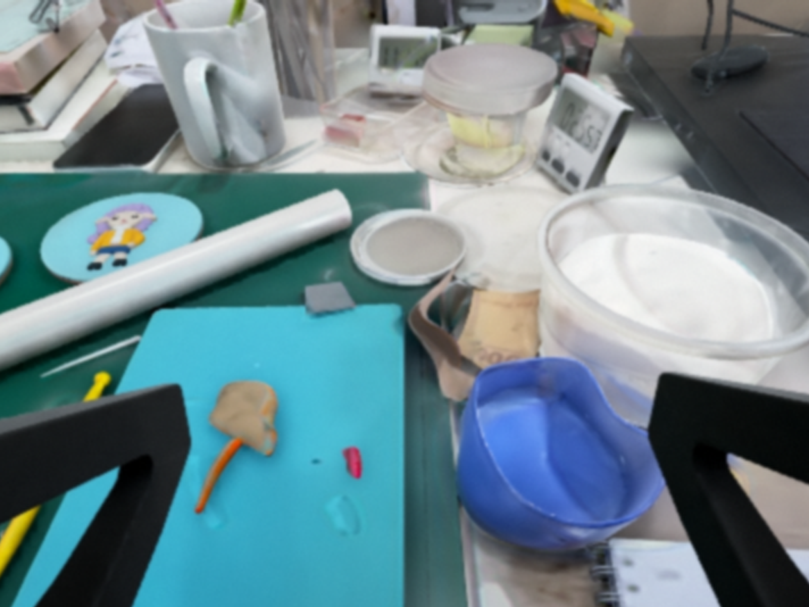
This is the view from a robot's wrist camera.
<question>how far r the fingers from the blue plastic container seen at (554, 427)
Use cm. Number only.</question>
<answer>15.3</answer>
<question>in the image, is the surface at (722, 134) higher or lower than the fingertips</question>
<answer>higher</answer>
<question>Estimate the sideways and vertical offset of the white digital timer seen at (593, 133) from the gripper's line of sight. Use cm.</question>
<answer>right 12.4, up 3.8</answer>
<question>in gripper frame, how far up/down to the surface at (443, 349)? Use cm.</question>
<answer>down 5.6</answer>
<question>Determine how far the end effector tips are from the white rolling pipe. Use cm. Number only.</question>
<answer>22.9</answer>
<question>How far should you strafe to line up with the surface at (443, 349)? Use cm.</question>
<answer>right 1.7</answer>
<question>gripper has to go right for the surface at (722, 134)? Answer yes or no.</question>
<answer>yes</answer>
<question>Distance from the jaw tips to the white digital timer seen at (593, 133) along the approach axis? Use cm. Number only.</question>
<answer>28.4</answer>
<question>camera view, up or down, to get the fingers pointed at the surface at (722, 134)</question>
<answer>up</answer>
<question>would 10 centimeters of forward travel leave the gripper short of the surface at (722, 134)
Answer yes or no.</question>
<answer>yes</answer>
